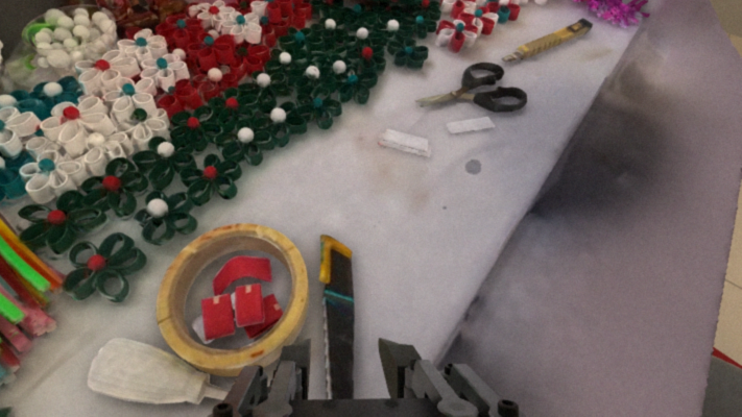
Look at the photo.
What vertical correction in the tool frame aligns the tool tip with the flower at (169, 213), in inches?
2.9 in up
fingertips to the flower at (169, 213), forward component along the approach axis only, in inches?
around 2.1 in
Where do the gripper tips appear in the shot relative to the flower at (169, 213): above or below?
below
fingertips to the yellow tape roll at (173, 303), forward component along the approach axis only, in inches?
around 0.6 in
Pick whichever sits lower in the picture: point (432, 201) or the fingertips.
the fingertips
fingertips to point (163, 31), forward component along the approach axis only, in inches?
around 5.9 in
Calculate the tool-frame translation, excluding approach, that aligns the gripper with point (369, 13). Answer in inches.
1.7 in right, then 12.6 in up
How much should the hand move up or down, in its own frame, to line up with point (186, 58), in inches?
9.1 in up
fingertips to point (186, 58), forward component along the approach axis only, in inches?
around 5.7 in
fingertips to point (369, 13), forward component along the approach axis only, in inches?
around 8.0 in
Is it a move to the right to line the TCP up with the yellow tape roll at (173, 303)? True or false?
false
